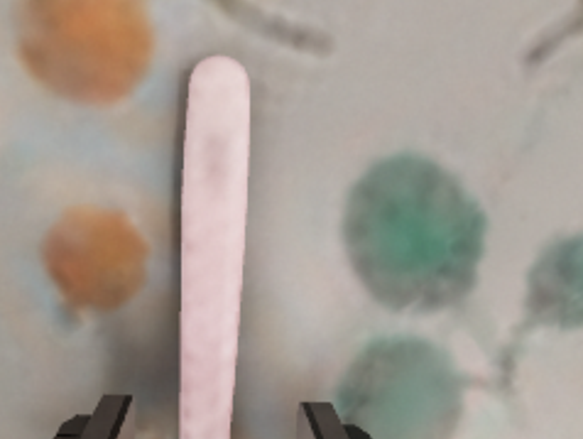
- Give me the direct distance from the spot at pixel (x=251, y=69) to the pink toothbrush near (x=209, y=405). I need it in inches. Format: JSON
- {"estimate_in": 2.9}
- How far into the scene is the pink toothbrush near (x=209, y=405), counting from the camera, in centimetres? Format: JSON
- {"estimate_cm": 14.8}
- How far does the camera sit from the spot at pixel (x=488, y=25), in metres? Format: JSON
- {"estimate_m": 0.155}
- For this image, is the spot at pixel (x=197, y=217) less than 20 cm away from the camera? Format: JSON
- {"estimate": true}
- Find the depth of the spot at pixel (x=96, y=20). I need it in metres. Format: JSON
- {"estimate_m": 0.145}
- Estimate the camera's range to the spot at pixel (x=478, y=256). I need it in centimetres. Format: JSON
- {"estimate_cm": 16.0}
